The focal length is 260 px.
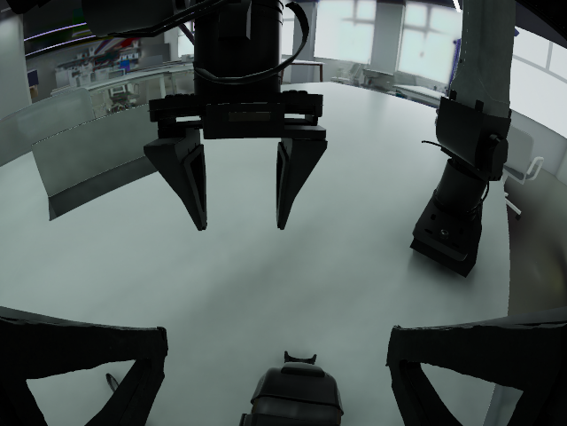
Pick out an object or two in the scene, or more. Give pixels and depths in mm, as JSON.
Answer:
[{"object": "rectangular panel", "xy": [116, 135], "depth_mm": 430}]

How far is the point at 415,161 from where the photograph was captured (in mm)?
535

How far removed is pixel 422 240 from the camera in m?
0.250

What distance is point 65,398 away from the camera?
0.115 m

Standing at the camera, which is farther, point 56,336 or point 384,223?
point 384,223

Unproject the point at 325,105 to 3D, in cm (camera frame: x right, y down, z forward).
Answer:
(16.9, -43.3, 95.4)

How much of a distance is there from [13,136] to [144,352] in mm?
1106

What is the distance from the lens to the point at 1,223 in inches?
10.73

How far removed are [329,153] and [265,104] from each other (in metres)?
0.421

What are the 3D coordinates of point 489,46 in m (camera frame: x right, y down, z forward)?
(0.197, -0.159, 0.149)

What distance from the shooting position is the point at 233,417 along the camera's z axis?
14.0 cm

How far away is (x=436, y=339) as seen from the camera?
0.157 feet

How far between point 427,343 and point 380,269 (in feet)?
0.755

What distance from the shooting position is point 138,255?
0.863 feet

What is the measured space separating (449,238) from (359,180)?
0.217 metres

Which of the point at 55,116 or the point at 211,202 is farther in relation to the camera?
the point at 55,116

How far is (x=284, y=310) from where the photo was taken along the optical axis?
8.77 inches

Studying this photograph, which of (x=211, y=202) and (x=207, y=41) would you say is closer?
(x=207, y=41)
